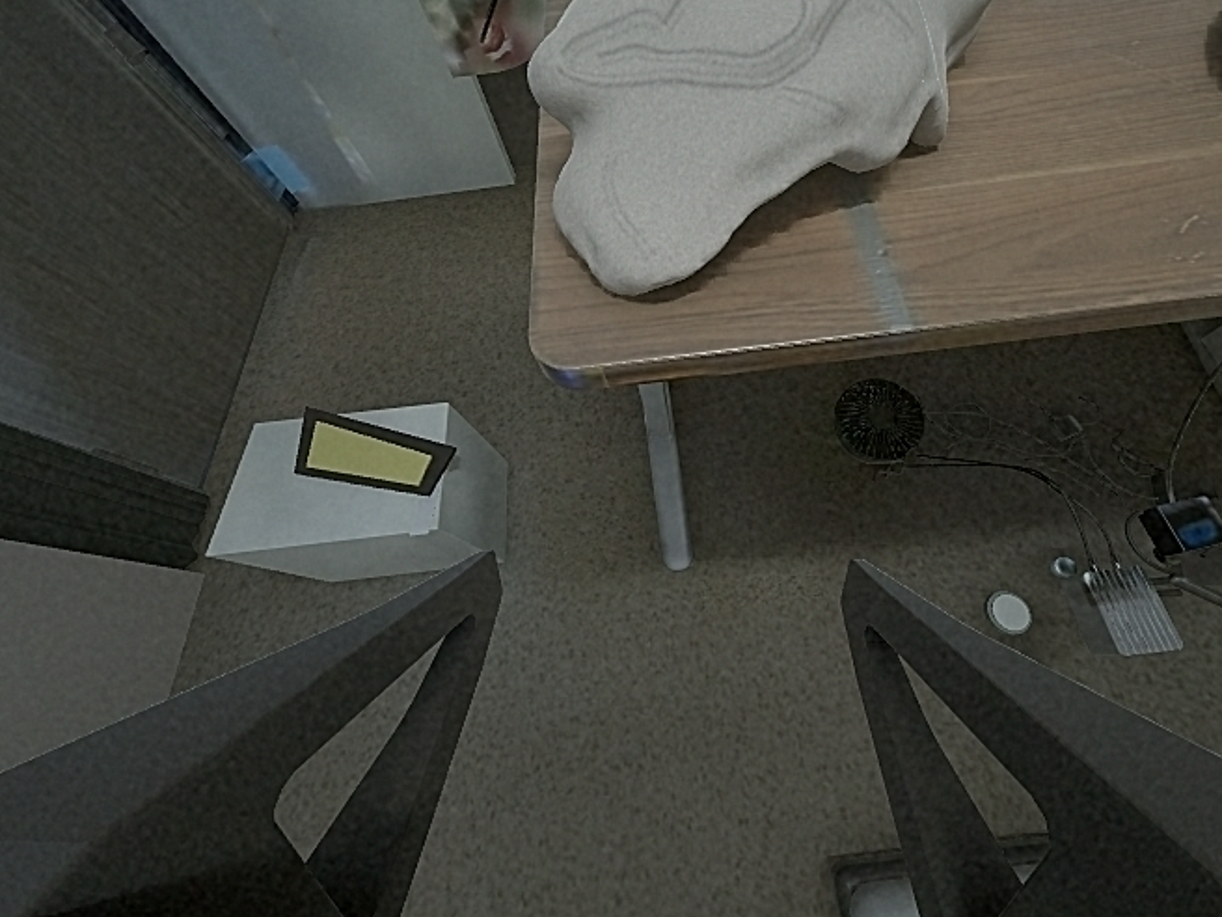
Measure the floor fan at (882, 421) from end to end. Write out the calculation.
True size ≈ 21.3 cm
Edge pixels: (833, 421), (925, 421)
Size in pixels = 925 - 833 = 92 px
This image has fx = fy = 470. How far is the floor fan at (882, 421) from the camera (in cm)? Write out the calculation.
Distance = focal length × true size / size in pixels = 470 × 21.3 / 92 = 108.8 cm
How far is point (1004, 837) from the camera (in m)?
0.854
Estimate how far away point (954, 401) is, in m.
1.212
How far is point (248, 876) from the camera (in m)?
0.052
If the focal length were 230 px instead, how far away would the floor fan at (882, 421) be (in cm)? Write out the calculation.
Distance = focal length × true size / size in pixels = 230 × 21.3 / 92 = 53.2 cm
